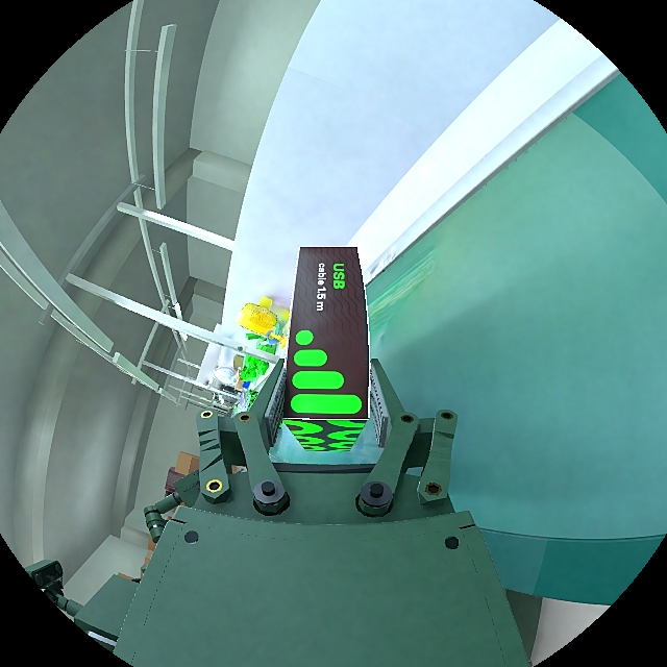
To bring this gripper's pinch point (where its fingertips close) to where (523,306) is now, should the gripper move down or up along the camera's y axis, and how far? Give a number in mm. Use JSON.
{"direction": "up", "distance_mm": 53}

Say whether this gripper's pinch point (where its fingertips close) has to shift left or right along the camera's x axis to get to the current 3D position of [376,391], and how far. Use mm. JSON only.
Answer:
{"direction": "right", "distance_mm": 29}

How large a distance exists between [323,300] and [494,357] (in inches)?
6.56

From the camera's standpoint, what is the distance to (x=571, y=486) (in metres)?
0.108

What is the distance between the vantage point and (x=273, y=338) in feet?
4.071

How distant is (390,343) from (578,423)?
30.2 centimetres

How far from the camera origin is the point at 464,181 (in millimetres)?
331

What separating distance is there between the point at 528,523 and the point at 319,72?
0.761m

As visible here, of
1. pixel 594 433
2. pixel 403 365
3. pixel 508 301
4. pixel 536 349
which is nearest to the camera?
pixel 594 433

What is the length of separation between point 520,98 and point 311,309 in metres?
0.474

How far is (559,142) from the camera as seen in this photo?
0.172 meters

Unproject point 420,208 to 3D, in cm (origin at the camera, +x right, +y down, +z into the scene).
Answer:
(16.7, -23.9, 45.8)

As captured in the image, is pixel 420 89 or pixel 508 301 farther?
pixel 420 89

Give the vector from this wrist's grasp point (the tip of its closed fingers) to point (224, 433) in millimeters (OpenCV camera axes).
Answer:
(-47, 18, -83)

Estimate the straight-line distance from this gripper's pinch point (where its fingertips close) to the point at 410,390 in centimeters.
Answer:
16.9

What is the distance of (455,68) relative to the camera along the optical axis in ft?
1.006

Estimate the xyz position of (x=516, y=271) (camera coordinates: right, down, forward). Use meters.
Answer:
(0.183, -0.062, 0.221)

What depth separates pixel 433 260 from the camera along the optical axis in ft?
1.222

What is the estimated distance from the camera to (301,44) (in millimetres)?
316

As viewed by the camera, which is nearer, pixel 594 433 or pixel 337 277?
pixel 594 433

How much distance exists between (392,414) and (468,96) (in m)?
0.642

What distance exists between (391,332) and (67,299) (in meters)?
1.092

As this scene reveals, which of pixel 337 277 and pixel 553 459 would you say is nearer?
pixel 553 459

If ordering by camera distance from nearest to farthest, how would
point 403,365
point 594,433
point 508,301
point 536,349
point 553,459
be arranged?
point 594,433 < point 553,459 < point 536,349 < point 508,301 < point 403,365

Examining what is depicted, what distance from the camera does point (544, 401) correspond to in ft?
0.513

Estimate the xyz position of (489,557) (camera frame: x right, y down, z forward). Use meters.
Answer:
(0.041, 0.059, 0.045)

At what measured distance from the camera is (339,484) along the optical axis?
86mm
